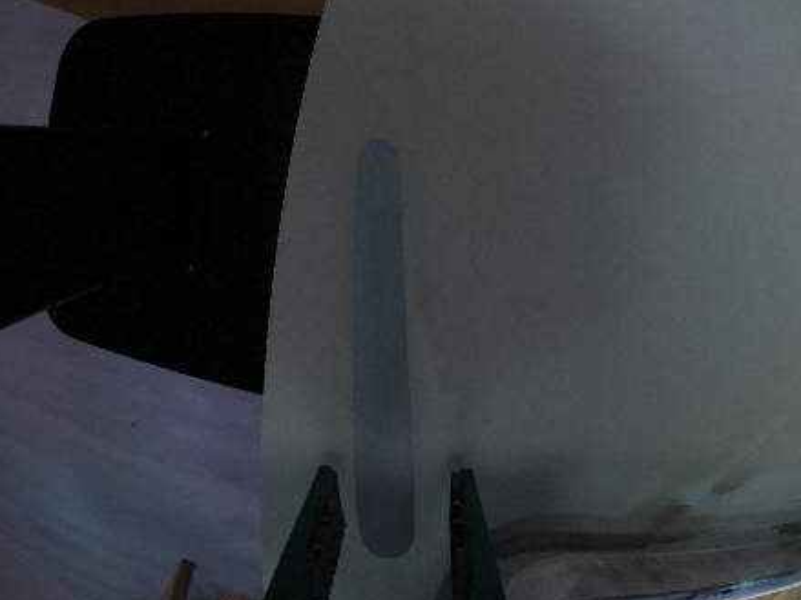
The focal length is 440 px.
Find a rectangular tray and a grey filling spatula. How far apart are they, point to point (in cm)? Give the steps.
Rectangular tray: pixel (697, 580), depth ≈ 14.0 cm
Grey filling spatula: pixel (385, 362), depth ≈ 14.2 cm
Offset in the image plane ≈ 17.6 cm
Depth offset = 14.2 - 14.0 = 0.2 cm
Total distance = √(offset in the image plane² + depth offset²) = √(17.6² + 0.2²) = 17.6 cm
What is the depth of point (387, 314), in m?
0.138
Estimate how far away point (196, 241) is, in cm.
46.4
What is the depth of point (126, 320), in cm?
50.1
